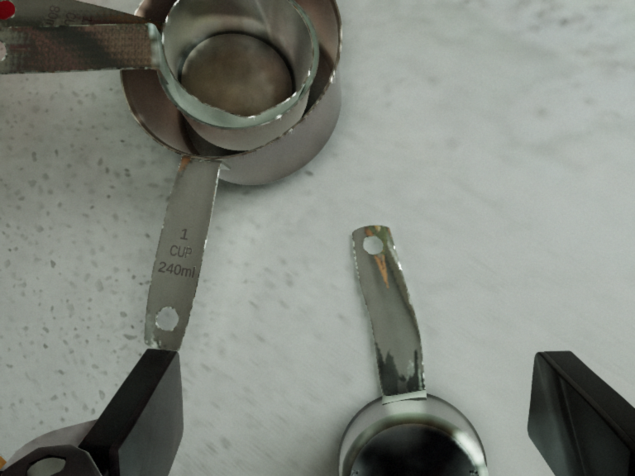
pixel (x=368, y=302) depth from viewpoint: 21.6 centimeters
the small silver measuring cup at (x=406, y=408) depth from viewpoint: 18.3 centimeters
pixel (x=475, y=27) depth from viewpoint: 23.7 centimeters
